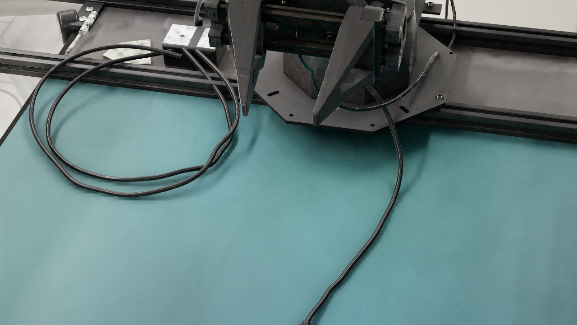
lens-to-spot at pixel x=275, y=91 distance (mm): 1203
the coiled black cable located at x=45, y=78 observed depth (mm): 1268
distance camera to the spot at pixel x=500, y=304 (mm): 1026
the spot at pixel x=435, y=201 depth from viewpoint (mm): 1130
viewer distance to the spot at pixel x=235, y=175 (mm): 1167
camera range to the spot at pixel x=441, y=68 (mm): 1228
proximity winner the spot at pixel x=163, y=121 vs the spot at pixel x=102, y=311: spot at pixel x=102, y=311
